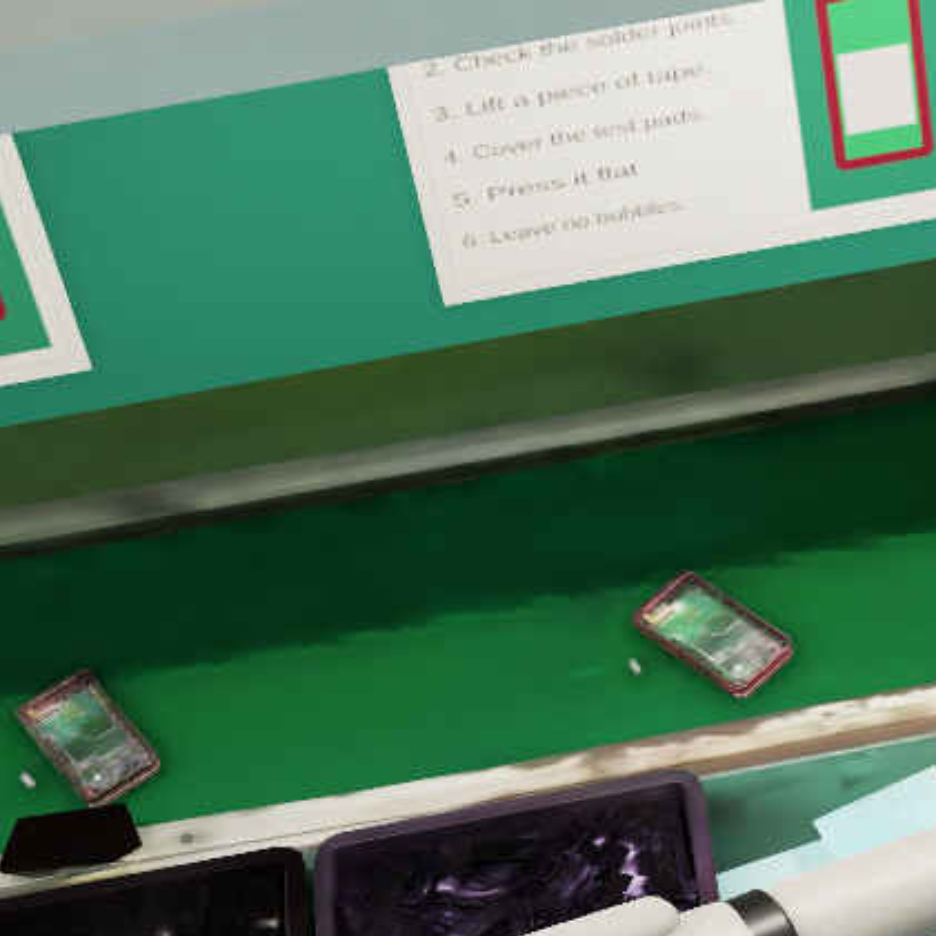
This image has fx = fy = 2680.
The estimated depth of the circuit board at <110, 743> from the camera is 1.8 m.
